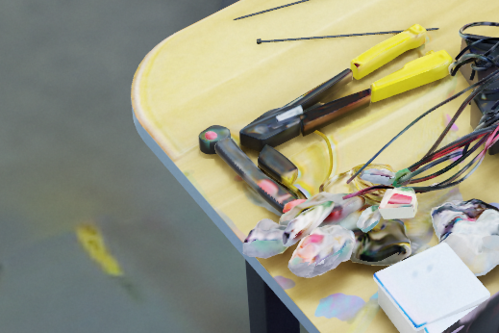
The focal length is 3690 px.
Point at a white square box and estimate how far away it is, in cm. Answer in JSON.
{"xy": [425, 294], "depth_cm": 371.3}
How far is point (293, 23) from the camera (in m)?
4.041
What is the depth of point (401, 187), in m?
3.800
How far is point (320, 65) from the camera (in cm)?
399.7
